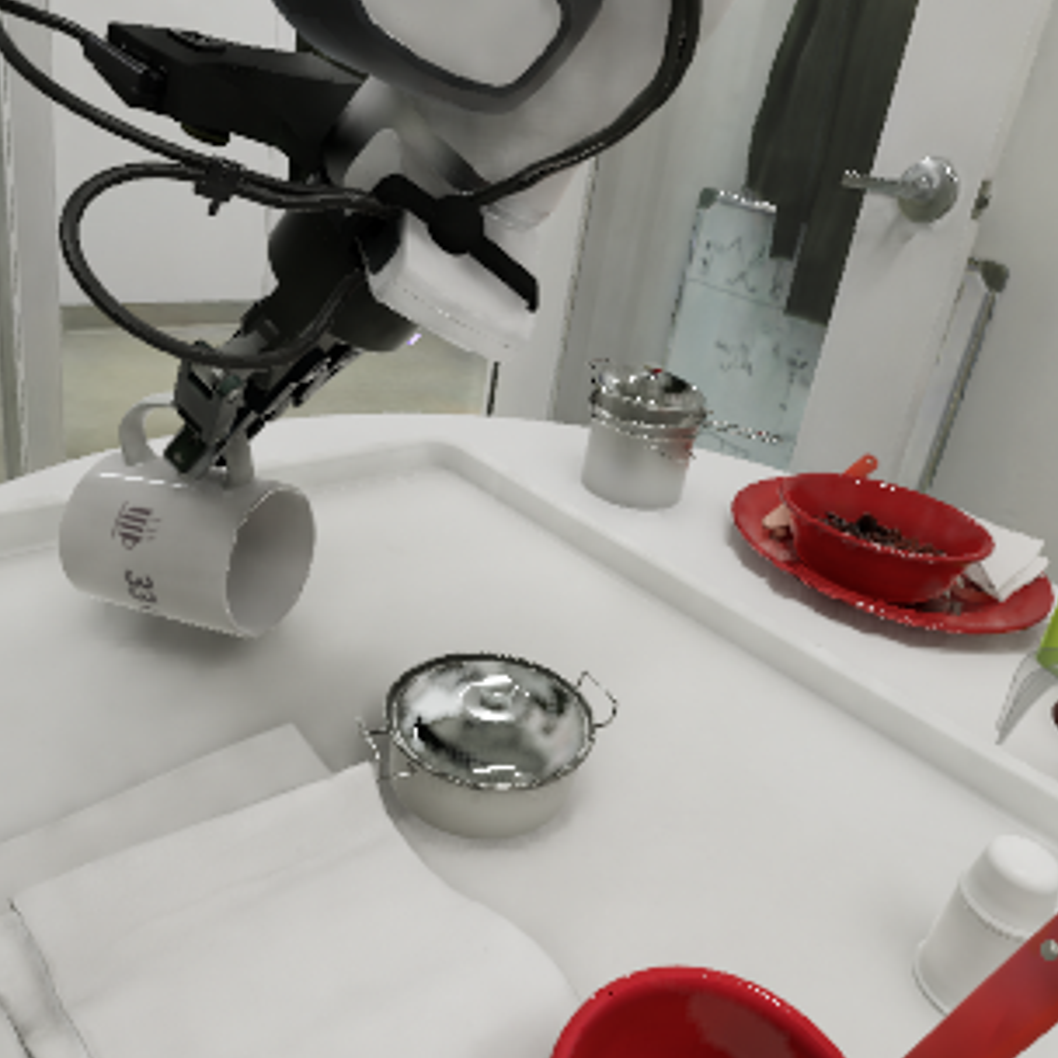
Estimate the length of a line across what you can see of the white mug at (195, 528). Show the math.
True size ≈ 12.2 cm
Opposite edges: (87, 472), (302, 585)
Size in pixels = √((302 - 87)² + (585 - 472)²) = 243 px
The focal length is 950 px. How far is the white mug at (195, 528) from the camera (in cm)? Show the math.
Depth = focal length · true size / size in pixels = 950 · 12.2 / 243 = 47.7 cm
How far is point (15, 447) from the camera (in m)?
1.452
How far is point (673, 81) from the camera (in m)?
0.307
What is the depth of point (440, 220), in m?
0.335
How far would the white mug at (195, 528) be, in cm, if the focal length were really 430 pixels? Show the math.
Depth = focal length · true size / size in pixels = 430 · 12.2 / 243 = 21.6 cm
